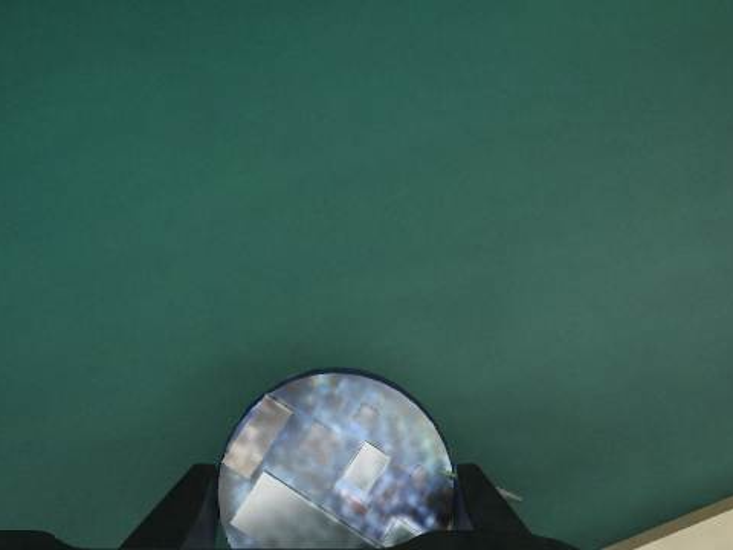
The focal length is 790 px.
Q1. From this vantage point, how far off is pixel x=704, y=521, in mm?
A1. I'd say 187 mm.

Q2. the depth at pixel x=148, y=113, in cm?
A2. Pixel x=148, y=113 sits about 19.5 cm away.

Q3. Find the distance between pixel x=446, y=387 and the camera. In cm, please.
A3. 19.4 cm or so.

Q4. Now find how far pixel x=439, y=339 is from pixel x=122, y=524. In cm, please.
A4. Approximately 8.9 cm.

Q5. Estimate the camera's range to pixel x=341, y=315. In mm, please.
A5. It's about 194 mm away.

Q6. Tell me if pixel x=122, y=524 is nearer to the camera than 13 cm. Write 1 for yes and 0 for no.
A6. 0

